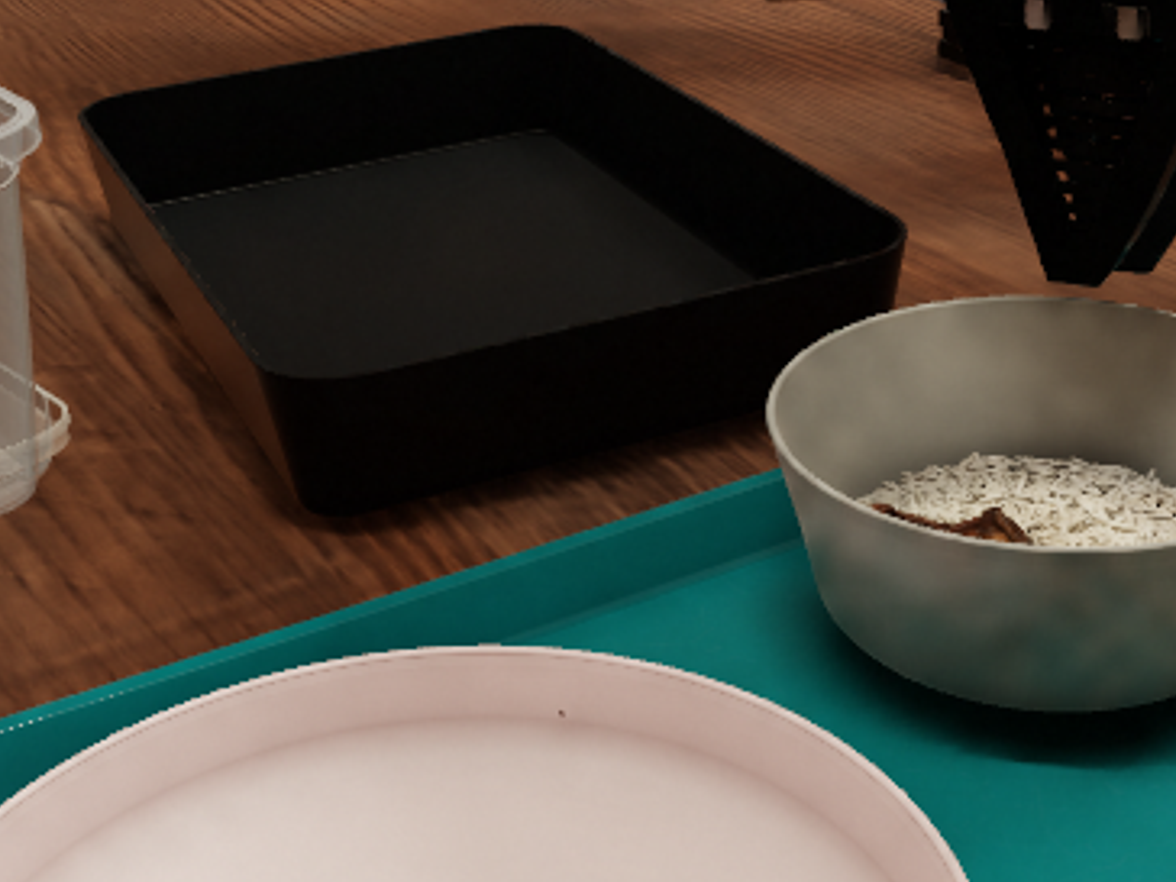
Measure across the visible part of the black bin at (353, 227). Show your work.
Physical size ≈ 19.3 cm
Edges: (178, 320), (807, 162)
Size in the image = √((807 − 178)² + (320 − 162)²) = 649 px
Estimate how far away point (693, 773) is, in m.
0.40
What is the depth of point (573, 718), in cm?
41.5
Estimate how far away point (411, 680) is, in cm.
41.8
